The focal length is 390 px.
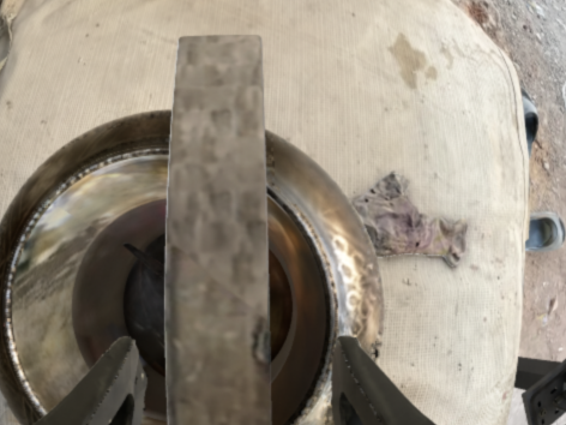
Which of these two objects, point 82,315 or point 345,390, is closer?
point 345,390

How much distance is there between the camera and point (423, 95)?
1.887ft

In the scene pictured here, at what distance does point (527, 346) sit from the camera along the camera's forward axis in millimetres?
876

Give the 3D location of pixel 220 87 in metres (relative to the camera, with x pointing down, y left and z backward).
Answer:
(-0.049, 0.024, -0.145)

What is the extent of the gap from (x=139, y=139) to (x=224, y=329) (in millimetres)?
84

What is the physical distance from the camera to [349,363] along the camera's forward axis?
0.084 m

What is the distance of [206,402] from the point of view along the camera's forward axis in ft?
0.395

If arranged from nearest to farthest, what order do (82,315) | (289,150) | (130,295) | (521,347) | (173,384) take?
(173,384), (289,150), (82,315), (130,295), (521,347)

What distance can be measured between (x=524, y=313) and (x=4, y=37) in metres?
1.362

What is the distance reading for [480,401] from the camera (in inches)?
18.97

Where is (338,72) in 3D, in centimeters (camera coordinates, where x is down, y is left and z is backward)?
(-21.3, -8.8, -56.7)

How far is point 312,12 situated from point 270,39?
0.308 feet

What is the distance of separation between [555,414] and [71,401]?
2.263 feet

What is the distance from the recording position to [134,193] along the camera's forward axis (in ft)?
0.604

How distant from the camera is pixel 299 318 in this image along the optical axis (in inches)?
7.50

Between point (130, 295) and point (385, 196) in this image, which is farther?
point (385, 196)

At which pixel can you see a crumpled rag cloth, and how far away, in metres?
(391, 205), 0.518 metres

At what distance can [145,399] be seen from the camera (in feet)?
0.696
